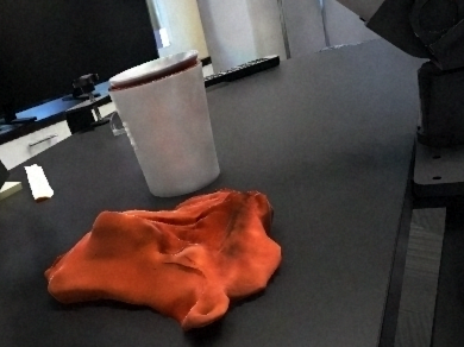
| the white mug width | 7.6 centimetres. |
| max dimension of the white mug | 10.8 centimetres. |
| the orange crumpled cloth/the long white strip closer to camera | The orange crumpled cloth. |
